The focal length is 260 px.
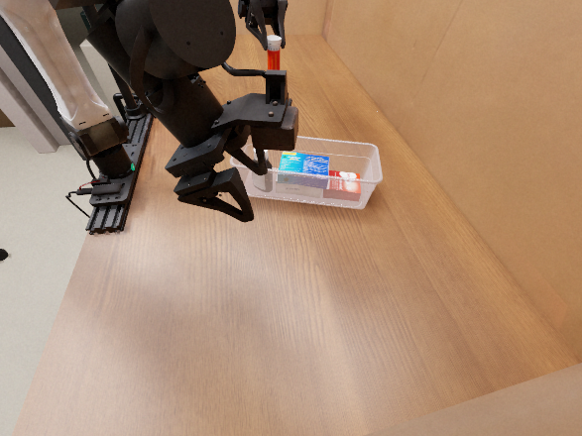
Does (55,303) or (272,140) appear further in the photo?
(55,303)

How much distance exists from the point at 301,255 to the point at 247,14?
51.8 centimetres

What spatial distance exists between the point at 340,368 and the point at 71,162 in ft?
6.963

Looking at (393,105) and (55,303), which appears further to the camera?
(55,303)

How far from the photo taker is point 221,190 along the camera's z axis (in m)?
0.251

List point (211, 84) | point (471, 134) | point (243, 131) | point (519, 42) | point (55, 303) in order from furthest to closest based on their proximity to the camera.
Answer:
point (55, 303) → point (211, 84) → point (471, 134) → point (519, 42) → point (243, 131)

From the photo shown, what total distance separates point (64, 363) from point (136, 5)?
47.4 cm

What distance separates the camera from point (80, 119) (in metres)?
0.446

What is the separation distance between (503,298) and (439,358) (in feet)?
0.608

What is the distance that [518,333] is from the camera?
0.435 m

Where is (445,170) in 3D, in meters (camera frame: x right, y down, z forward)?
(0.389, -0.118, 0.638)

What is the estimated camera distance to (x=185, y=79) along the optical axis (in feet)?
0.735

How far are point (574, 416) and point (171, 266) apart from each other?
1.703 feet

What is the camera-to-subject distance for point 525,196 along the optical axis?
46.5 cm

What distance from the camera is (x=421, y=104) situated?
69.7 cm

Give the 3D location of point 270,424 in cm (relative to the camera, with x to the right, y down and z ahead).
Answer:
(-2.7, 27.4, 35.2)

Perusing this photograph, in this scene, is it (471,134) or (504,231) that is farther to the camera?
(471,134)

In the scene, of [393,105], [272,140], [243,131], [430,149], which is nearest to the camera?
[272,140]

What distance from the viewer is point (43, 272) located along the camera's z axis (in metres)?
1.264

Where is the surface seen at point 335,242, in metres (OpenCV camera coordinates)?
(0.094, 0.050, 0.538)

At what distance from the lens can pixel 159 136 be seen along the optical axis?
29.26 inches

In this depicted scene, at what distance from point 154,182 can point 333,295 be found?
48.6 centimetres

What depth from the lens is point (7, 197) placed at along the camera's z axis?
1544 millimetres
